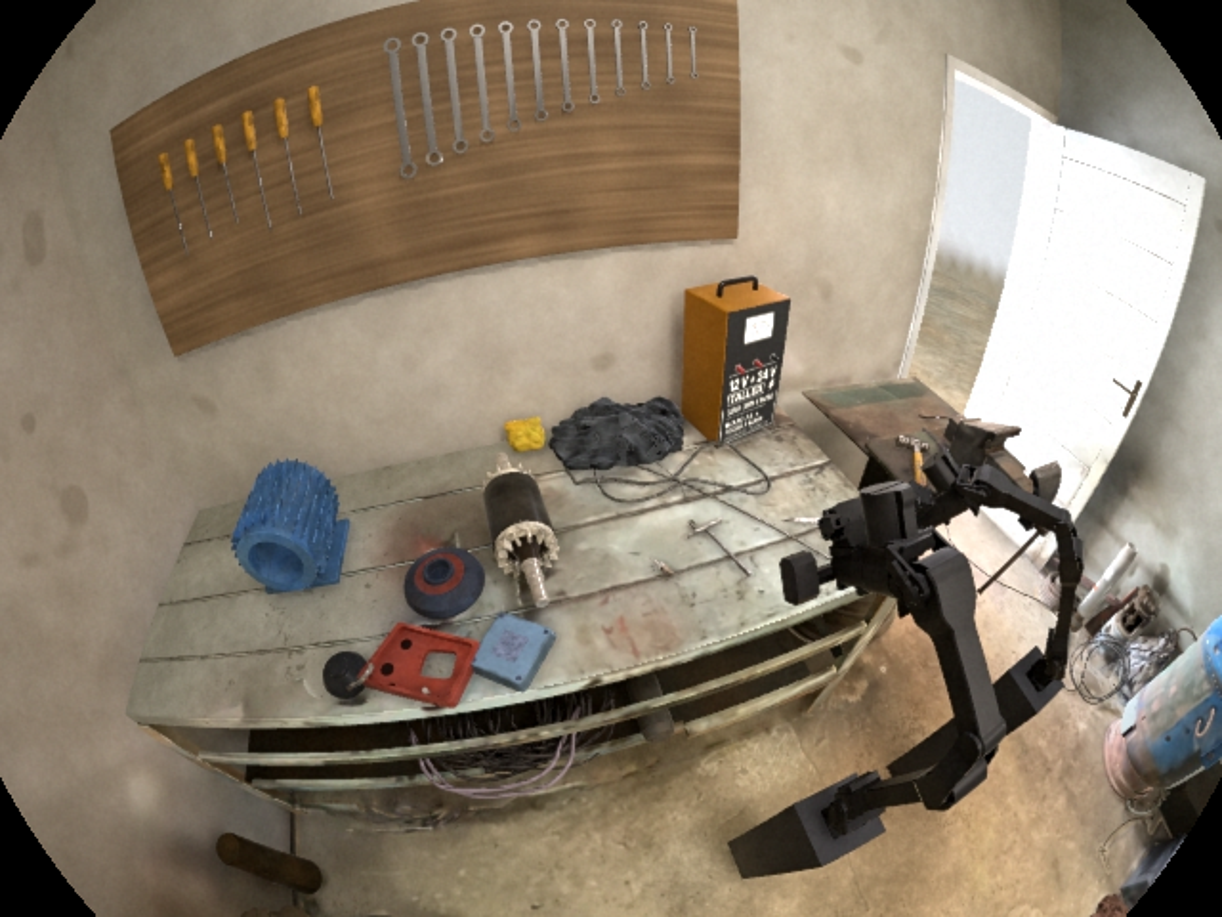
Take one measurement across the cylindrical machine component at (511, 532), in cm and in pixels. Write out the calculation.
Actual size ≈ 12.7 cm
Edges: (490, 540), (549, 520)
Size in the image = √((549 - 490)² + (540 - 520)²) = 62 px
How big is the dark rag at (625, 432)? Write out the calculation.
Actual size ≈ 36.6 cm
Edges: (551, 435), (683, 431)
Size in the image = √((683 - 551)² + (435 - 431)²) = 132 px
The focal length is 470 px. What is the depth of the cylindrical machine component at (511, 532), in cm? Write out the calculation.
Distance from the camera = focal length × actual size / size in the image = 470 × 12.7 / 62 = 96.3 cm
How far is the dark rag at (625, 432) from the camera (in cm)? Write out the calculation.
Distance from the camera = focal length × actual size / size in the image = 470 × 36.6 / 132 = 130.3 cm
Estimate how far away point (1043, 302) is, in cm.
145.9
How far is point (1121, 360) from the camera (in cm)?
111.1
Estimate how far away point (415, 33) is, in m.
0.664
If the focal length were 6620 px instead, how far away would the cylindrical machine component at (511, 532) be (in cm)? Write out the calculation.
Distance from the camera = focal length × actual size / size in the image = 6620 × 12.7 / 62 = 1356.0 cm
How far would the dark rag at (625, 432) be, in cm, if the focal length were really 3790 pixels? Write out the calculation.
Distance from the camera = focal length × actual size / size in the image = 3790 × 36.6 / 132 = 1050.9 cm
